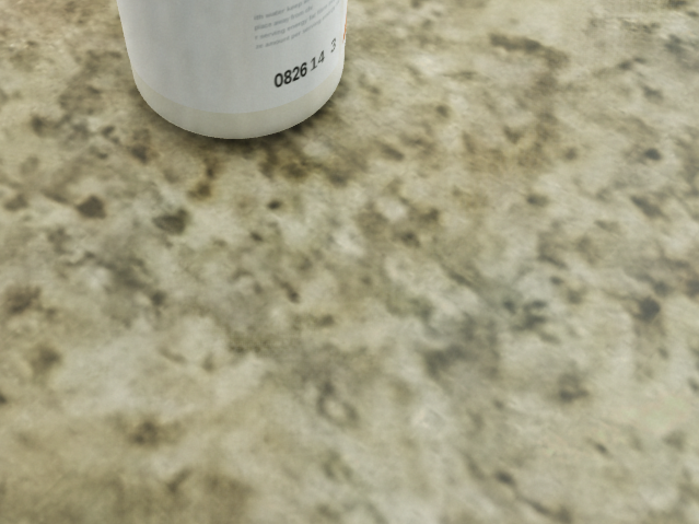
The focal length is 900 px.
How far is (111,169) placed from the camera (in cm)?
19.8

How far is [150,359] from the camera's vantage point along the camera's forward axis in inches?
6.75

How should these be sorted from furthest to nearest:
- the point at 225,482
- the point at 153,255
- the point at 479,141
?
the point at 479,141 → the point at 153,255 → the point at 225,482

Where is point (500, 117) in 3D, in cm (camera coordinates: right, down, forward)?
(3.5, -3.3, 21.1)

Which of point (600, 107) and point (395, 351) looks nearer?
point (395, 351)

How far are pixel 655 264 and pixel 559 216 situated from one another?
0.072 feet

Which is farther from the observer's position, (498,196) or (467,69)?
(467,69)

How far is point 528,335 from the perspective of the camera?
17.8 cm

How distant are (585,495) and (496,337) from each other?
34 mm

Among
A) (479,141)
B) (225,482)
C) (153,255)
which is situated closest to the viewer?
(225,482)

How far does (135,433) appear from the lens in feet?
0.533

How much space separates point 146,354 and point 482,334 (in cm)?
6.6

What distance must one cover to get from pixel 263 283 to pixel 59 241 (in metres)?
0.044

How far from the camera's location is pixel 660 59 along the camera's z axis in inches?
8.82

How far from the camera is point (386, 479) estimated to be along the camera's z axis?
160 mm

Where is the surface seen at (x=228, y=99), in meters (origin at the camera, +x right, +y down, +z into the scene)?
(-0.026, -0.035, 0.190)

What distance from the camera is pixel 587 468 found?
16.3 centimetres

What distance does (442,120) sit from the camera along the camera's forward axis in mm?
210

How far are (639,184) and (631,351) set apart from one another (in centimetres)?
4.3

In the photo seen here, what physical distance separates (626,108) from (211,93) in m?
0.097

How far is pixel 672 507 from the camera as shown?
0.523 ft

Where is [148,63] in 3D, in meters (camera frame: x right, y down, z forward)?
(-0.043, -0.042, 0.191)

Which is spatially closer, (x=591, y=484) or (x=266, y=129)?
(x=591, y=484)
